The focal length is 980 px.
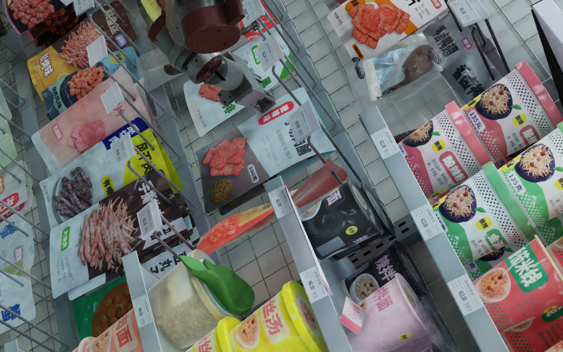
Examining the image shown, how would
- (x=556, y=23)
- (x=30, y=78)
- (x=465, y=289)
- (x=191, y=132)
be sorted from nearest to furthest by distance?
(x=465, y=289), (x=556, y=23), (x=191, y=132), (x=30, y=78)

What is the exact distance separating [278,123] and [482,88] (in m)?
0.38

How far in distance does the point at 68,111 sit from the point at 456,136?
0.95 m

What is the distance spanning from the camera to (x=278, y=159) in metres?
1.70

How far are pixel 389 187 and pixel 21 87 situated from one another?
1026 millimetres

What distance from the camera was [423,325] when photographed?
4.151 ft

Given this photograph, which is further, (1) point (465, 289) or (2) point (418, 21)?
(2) point (418, 21)

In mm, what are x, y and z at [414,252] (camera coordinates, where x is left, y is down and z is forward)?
(-222, 127, 1635)

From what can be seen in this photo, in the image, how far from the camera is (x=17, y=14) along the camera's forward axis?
2.29 meters

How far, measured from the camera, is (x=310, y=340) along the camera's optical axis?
1282mm

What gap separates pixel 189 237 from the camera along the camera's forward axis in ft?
5.89

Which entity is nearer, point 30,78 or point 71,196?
point 71,196

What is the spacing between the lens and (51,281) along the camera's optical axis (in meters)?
1.82

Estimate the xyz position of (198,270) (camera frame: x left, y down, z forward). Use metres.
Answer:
(0.118, 0.135, 1.395)

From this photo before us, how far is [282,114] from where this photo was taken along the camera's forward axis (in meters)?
1.76

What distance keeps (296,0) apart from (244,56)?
0.24 m

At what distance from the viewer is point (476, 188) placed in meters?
1.28
